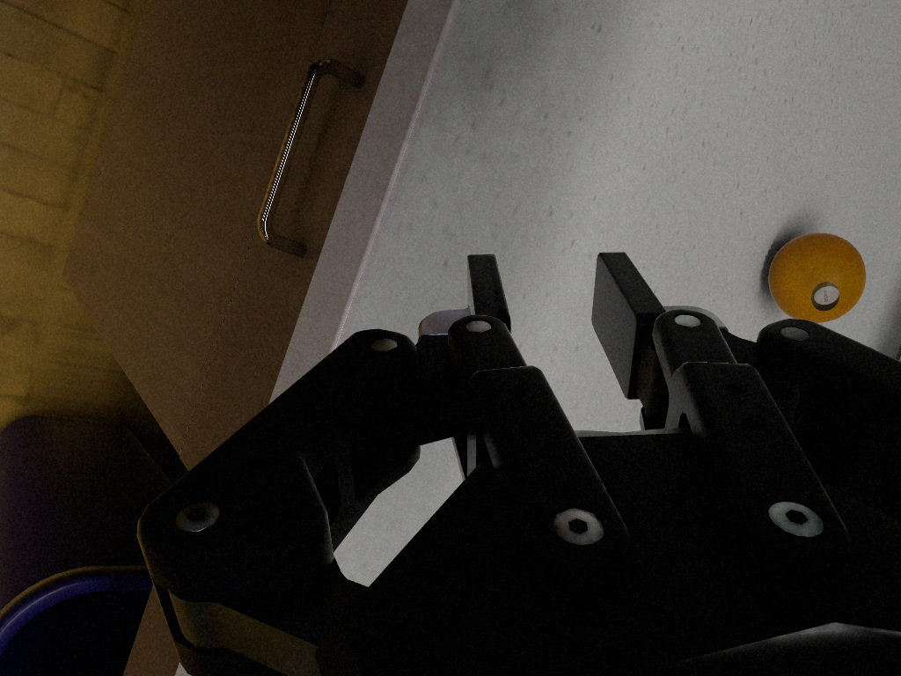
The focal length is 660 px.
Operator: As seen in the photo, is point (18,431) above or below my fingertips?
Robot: Below.
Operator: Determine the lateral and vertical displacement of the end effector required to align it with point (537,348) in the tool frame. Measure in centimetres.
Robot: right 2.5 / down 10.0
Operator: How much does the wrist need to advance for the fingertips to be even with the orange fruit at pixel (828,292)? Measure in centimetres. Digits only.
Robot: 22.0
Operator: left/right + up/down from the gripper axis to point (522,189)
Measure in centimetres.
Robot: right 1.3 / down 1.6
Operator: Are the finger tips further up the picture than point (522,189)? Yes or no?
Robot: No.
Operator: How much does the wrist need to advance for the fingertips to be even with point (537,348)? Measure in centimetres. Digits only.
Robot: 14.1
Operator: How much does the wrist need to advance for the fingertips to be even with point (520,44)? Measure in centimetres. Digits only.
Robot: 15.2
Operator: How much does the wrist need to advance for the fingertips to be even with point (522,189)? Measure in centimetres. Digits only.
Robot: 14.5
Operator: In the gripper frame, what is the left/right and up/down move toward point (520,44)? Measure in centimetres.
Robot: right 1.0 / up 4.5
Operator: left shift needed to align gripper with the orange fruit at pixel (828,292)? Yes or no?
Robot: No.
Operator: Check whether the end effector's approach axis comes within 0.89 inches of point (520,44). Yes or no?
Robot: No.
